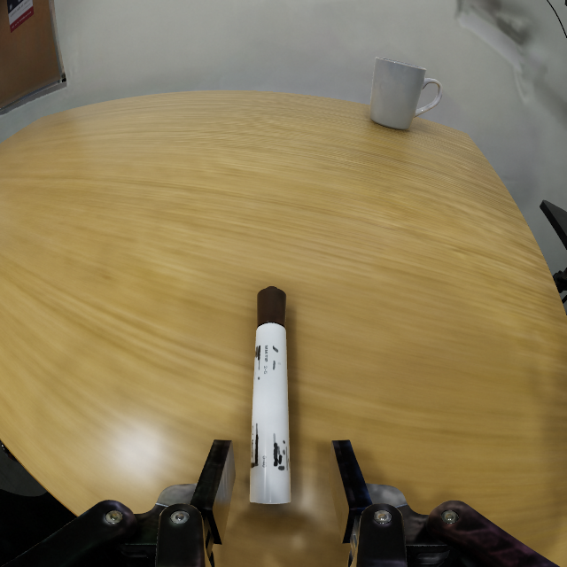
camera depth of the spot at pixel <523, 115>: 50 centimeters
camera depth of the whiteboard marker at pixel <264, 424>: 12 centimeters
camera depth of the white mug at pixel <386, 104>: 39 centimeters
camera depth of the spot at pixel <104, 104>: 64 centimeters
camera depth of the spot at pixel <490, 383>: 14 centimeters
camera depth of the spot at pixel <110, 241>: 22 centimeters
